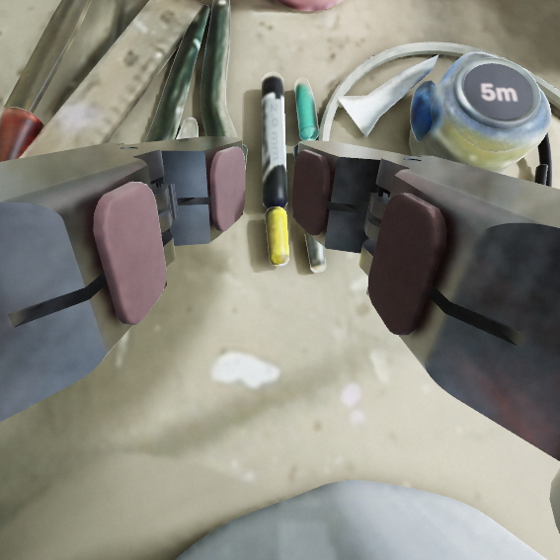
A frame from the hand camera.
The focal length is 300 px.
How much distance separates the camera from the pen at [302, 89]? 216 millimeters
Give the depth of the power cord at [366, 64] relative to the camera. 230 millimeters
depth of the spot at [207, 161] 99 millimeters
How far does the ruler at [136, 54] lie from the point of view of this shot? 224 millimeters
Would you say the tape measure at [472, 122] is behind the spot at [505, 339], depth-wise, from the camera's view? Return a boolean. true
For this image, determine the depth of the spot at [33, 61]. 211 millimeters
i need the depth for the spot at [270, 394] 178 millimeters
